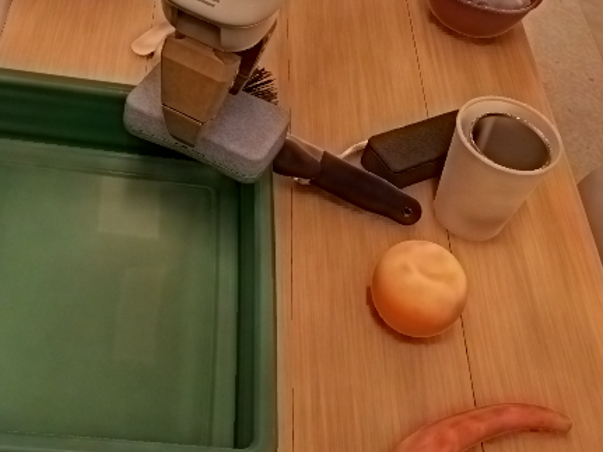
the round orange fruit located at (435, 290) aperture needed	7.6 centimeters
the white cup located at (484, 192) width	8.2 centimeters
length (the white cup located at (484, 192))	12.9 centimeters
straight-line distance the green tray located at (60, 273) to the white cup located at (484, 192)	35.5 centimeters
